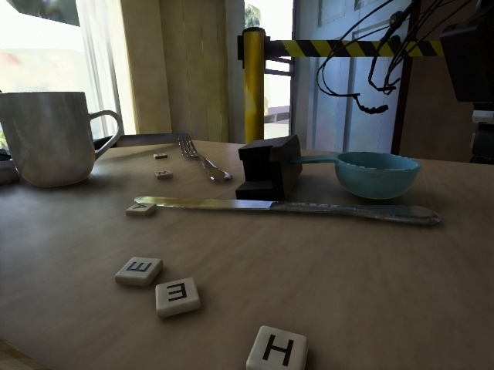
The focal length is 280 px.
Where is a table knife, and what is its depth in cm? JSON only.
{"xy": [420, 213], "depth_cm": 20.2}
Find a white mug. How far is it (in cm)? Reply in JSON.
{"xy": [55, 143], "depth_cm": 28.8}
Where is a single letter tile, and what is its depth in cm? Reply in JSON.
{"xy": [137, 207], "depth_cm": 23.2}
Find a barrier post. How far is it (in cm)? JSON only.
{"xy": [250, 52], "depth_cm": 83.7}
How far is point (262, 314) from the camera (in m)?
0.123
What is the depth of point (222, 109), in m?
1.103
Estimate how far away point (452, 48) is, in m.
0.194
